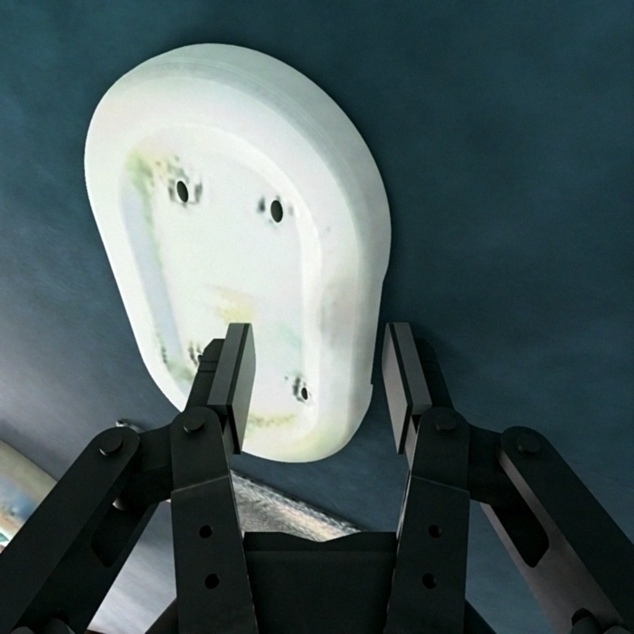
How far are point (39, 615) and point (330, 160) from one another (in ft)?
0.367

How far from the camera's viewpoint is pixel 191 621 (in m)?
0.071

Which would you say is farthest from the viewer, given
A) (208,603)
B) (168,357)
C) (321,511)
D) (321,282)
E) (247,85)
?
(321,511)

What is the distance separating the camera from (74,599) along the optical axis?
8.9 centimetres

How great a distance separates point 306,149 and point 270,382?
9.8 centimetres

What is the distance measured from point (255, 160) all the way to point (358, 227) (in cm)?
3.4

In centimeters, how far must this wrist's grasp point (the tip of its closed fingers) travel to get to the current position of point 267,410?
5.6

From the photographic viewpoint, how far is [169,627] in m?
0.075

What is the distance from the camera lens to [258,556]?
8.4cm

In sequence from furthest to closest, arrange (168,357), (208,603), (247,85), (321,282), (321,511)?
(321,511), (168,357), (321,282), (247,85), (208,603)

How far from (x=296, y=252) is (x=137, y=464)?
0.072m

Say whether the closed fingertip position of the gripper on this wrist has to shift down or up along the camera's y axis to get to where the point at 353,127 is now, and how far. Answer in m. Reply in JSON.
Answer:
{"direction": "up", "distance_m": 0.062}

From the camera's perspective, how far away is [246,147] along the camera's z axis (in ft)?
0.377

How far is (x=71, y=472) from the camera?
0.320 feet

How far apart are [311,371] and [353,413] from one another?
0.90 inches

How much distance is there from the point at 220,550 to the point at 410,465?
0.190 feet

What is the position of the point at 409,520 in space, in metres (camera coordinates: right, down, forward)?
(0.018, 0.039, 0.084)

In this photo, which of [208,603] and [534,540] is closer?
[208,603]

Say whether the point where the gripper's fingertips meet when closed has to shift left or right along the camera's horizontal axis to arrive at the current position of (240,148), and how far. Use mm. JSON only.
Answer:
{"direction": "left", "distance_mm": 21}

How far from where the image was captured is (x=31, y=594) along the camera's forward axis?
78 millimetres

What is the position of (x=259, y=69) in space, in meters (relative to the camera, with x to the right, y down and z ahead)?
(-0.014, -0.061, 0.107)

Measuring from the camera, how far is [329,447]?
18.0 centimetres

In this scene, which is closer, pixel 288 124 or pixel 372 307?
pixel 288 124

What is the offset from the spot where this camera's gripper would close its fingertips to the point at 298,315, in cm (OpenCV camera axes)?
(-0.7, -1.2, 0.3)

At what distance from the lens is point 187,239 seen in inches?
5.79

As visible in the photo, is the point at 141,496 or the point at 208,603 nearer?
the point at 208,603

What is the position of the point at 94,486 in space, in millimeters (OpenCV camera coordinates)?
(-48, 37, 95)
